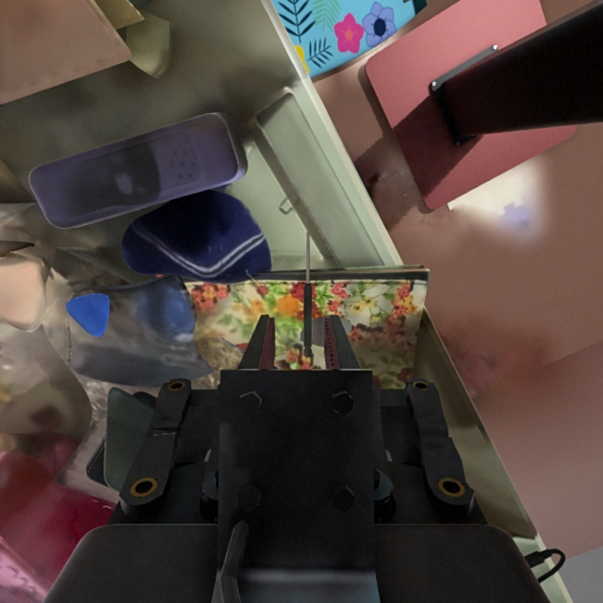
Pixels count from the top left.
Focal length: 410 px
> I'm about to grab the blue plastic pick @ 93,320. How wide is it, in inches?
Around 0.9 in across.
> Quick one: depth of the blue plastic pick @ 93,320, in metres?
Around 0.233 m.
